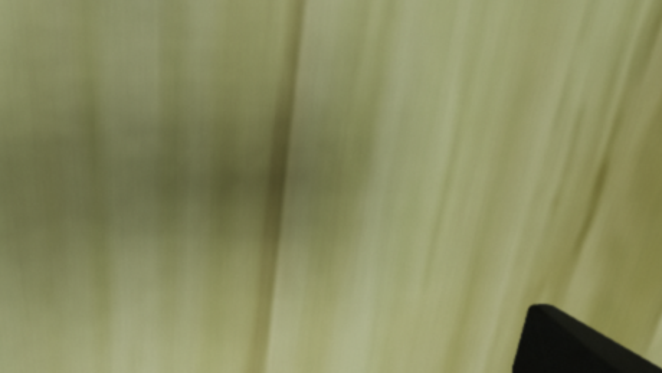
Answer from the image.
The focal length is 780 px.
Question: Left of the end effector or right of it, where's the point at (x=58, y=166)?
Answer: Left

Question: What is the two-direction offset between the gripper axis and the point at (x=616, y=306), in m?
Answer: Right by 0.142 meters and down by 0.107 meters

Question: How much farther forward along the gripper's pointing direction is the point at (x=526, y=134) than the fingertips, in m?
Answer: 0.129 meters

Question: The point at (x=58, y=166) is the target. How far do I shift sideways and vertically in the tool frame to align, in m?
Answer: Left by 0.051 meters and down by 0.047 meters

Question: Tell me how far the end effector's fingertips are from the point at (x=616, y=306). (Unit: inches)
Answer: 8.7 inches

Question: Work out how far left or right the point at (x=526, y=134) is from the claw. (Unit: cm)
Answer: Right by 9.6 centimeters

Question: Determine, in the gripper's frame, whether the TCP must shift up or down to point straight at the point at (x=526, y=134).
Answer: Down

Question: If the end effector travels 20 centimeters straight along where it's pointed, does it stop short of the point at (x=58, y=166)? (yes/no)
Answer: No

